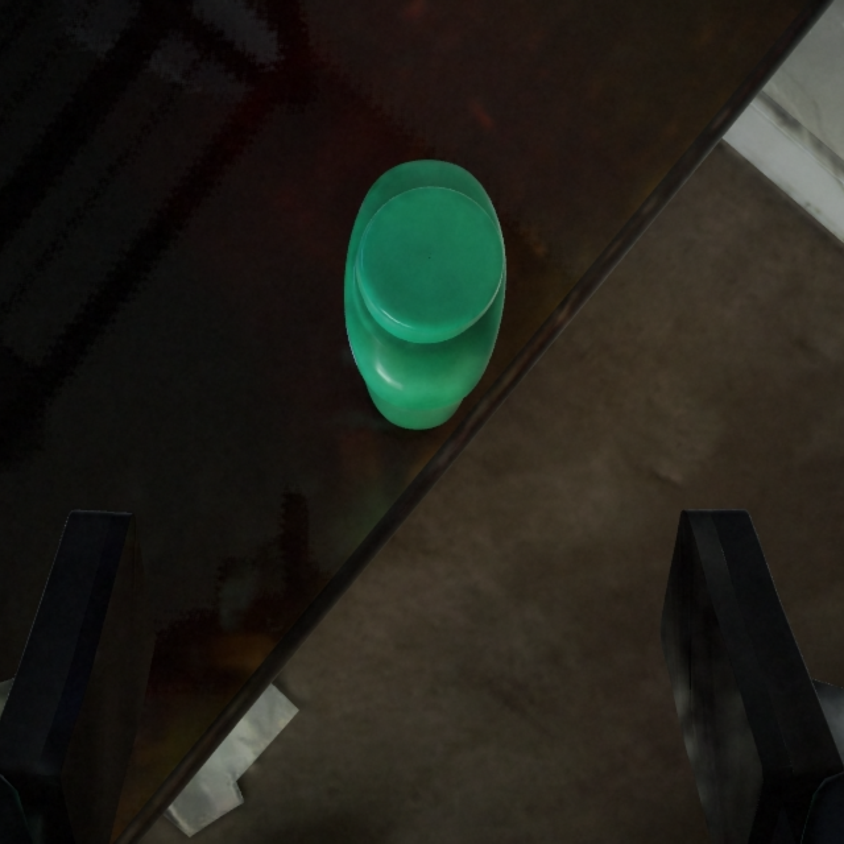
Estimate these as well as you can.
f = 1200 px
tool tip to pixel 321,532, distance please Something like 0.126 m.
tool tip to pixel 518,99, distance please Something like 0.159 m.
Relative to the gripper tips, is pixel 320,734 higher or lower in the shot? In the shot, pixel 320,734 appears lower than the gripper tips.
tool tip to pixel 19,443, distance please Something like 0.152 m.
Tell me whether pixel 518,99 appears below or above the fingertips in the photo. Pixel 518,99 appears above the fingertips in the photo.
